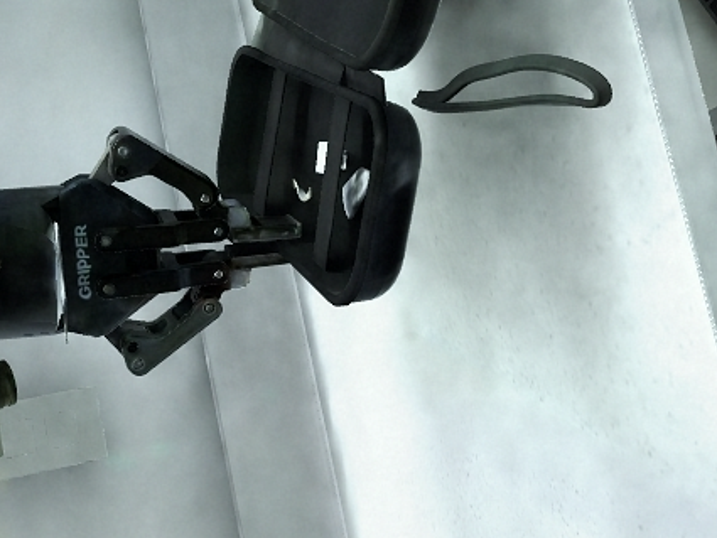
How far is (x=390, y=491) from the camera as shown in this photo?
841 mm

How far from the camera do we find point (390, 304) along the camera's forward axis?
0.78 meters

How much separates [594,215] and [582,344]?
0.07 m

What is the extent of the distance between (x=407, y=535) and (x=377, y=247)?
18.30 inches

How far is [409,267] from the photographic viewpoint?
0.73 metres

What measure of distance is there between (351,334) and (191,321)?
0.37 m

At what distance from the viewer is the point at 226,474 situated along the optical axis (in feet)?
3.19

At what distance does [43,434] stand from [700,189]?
687 mm

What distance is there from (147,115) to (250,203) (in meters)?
0.47

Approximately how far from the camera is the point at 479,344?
0.64 metres

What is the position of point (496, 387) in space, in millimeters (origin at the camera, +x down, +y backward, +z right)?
(76, -626, 89)

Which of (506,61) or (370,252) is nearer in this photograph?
(506,61)

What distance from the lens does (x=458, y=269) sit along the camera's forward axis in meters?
0.65

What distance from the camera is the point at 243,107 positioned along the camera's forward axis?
61.7cm

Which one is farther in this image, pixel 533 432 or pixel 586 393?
pixel 533 432

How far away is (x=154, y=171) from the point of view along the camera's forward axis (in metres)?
0.48

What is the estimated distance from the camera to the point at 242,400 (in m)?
0.98

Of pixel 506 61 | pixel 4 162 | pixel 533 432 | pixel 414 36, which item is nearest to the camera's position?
pixel 506 61

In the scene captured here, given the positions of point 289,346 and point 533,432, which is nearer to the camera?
point 533,432

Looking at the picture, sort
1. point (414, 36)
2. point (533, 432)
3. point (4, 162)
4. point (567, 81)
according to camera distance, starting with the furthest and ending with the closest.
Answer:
1. point (4, 162)
2. point (533, 432)
3. point (567, 81)
4. point (414, 36)

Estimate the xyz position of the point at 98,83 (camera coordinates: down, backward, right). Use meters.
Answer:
(-0.192, -1.005, -0.268)

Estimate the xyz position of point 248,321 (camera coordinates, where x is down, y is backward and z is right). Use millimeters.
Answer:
(53, -993, -112)

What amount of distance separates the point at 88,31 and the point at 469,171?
1.843 feet
